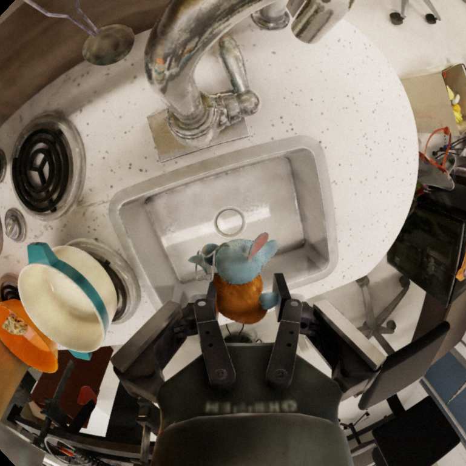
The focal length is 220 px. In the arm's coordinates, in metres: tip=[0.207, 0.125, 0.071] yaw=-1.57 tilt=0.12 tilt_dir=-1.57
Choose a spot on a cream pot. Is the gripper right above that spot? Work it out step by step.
Cream pot: pixel (61, 310)
Going straight down, the gripper lands at: (232, 226)
Gap right in the picture ~ -0.251 m
Gap up in the picture ~ -0.079 m
Picture right, in the arm's axes = (cos(yaw), sin(yaw)) = (cos(-1.57), sin(-1.57)) = (0.001, -1.000)
Picture up, in the arm's axes = (-sin(yaw), cos(yaw)) = (1.000, 0.001)
Move = gap right * picture right + gap up * picture up = -0.251 * (0.001, -1.000) + (-0.079) * (1.000, 0.001) = (-0.079, 0.251) m
Goal = tip + move = (0.207, 0.125) + (-0.079, 0.251) = (0.128, 0.376) m
Distance to move = sqrt((-0.079)**2 + 0.251**2) = 0.263 m
Lined up (within 0.02 m)? 0.263 >= 0.02, so no
